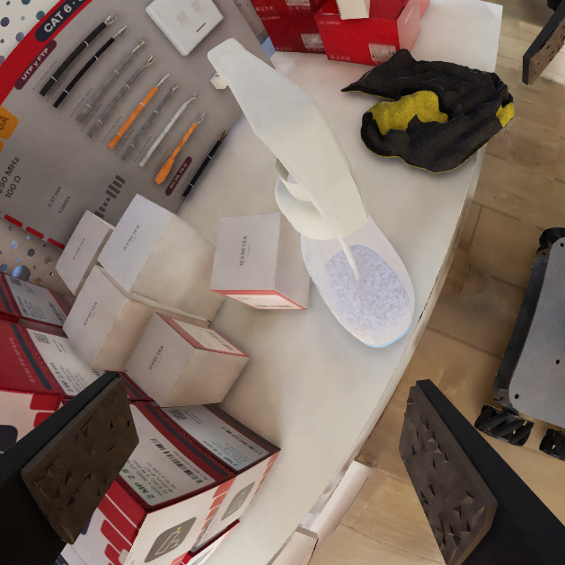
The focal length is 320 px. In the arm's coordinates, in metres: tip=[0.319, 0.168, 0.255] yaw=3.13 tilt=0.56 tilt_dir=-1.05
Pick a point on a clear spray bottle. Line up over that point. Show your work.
Clear spray bottle: pixel (344, 270)
Spot straight below the gripper: (358, 380)
Offset right in the image ~ 0.016 m (measured parallel to the ground, though from here the point appears left of the landing spot)
Offset up in the image ~ 0.057 m
Image right, in the arm's axes = (cos(yaw), sin(yaw)) = (cos(3.13), sin(3.13)) = (-1.000, 0.012)
Image up, in the arm's axes = (-sin(yaw), cos(yaw)) = (-0.012, -1.000)
Move = offset right * image right + offset up * image up = 0.016 * (-1.000, 0.012) + 0.057 * (-0.012, -1.000) = (-0.017, -0.057) m
New position = tip + move = (0.319, 0.168) + (-0.017, -0.057) = (0.302, 0.111) m
Distance to move = sqrt((-0.017)**2 + (-0.057)**2) = 0.059 m
Lined up before moving (within 0.02 m)? 0.059 >= 0.02, so no
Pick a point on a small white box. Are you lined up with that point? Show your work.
Small white box: pixel (251, 269)
Spot straight below the gripper: (358, 380)
Offset right in the image ~ -0.068 m
Offset up in the image ~ 0.089 m
Image right, in the arm's axes = (cos(yaw), sin(yaw)) = (cos(3.13), sin(3.13)) = (-1.000, 0.012)
Image up, in the arm's axes = (-sin(yaw), cos(yaw)) = (-0.012, -1.000)
Move = offset right * image right + offset up * image up = -0.068 * (-1.000, 0.012) + 0.089 * (-0.012, -1.000) = (0.067, -0.090) m
New position = tip + move = (0.319, 0.168) + (0.067, -0.090) = (0.386, 0.078) m
Distance to move = sqrt(0.067**2 + (-0.090)**2) = 0.112 m
Lined up (within 0.02 m)? 0.112 >= 0.02, so no
